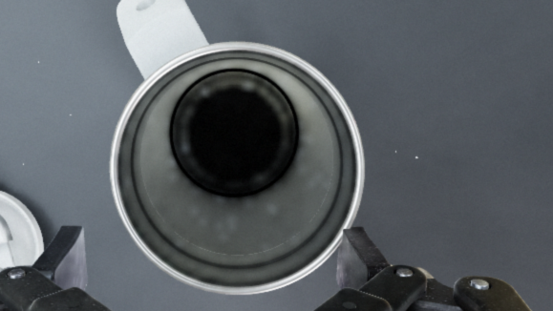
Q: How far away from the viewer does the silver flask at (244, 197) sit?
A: I'd estimate 0.415 meters.
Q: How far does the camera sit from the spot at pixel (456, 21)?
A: Depth: 0.425 meters.
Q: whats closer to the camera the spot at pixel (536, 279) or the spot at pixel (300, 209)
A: That would be the spot at pixel (300, 209).
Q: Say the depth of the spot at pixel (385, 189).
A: About 0.433 meters.
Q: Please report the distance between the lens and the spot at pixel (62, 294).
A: That's 0.129 meters.
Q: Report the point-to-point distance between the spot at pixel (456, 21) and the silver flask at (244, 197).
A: Around 0.191 meters, point to point.
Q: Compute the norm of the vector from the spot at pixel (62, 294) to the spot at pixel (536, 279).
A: It comes to 0.403 meters.
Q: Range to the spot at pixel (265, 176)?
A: Around 0.422 meters.
